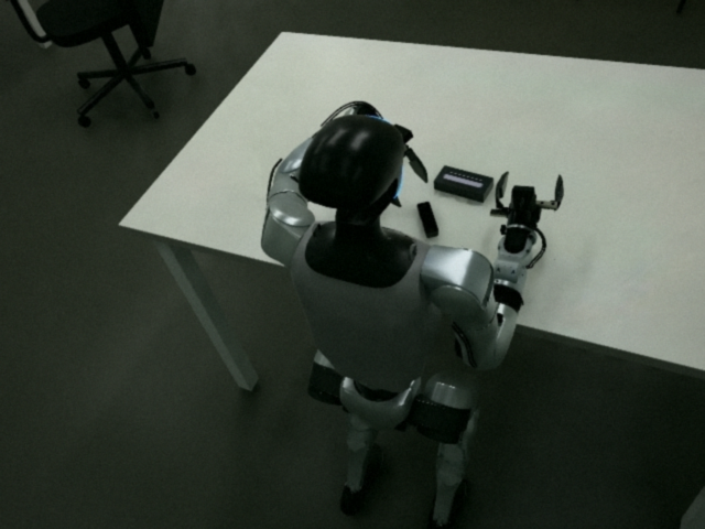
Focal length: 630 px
Tell me how far into the scene the black box lid located at (477, 192) sits, measured from the camera. (in m) Format: JSON
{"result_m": 1.27}
In this picture, how far from the camera is pixel (379, 243), in m? Format: JSON
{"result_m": 0.84}
How far is pixel (464, 346) away from the black box lid located at (477, 192), in m? Format: JSON
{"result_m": 0.43}
